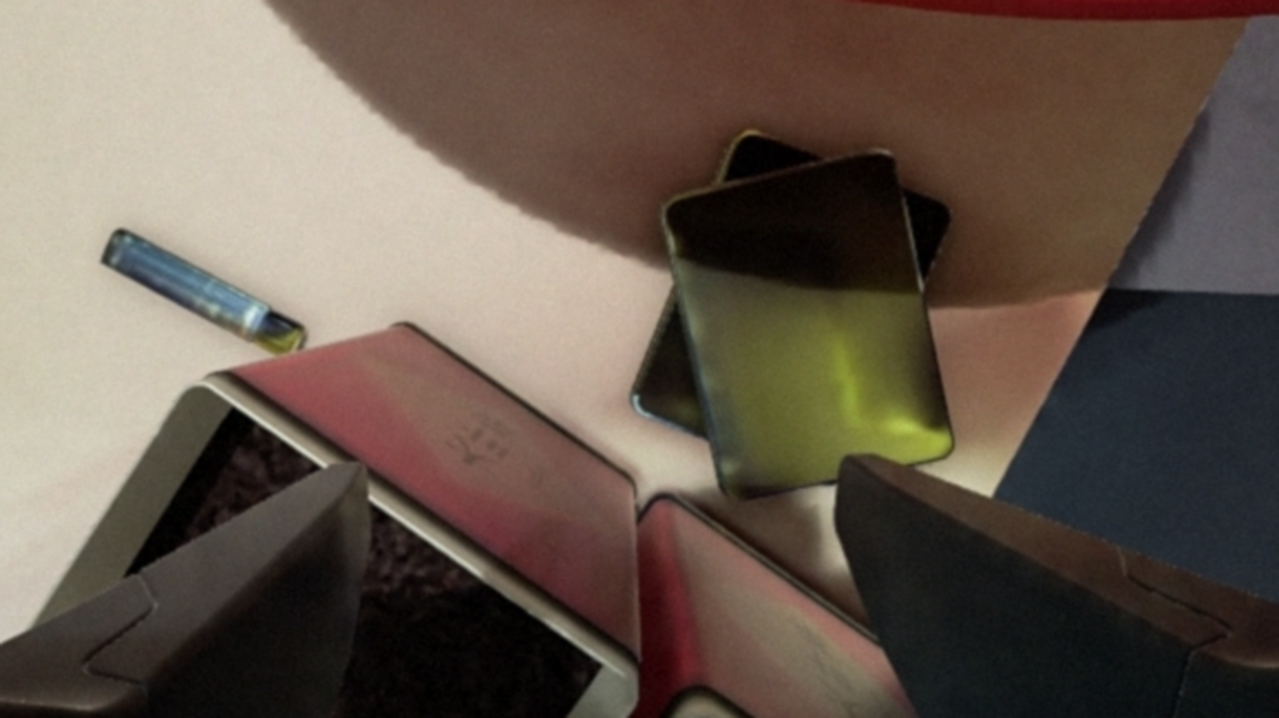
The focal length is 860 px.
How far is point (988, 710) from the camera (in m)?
0.079
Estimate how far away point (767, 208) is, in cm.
33.5
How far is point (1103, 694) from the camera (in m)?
0.066
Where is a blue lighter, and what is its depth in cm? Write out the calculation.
Position in the image: (202, 290)
Endpoints: (107, 243), (297, 344)
Size in the image = sqrt((297 - 107)^2 + (344 - 243)^2) = 215 px
Physical size ≈ 9.1 cm
Distance from the camera = focal length * physical size / size in the image = 860 * 9.1 / 215 = 36.4 cm
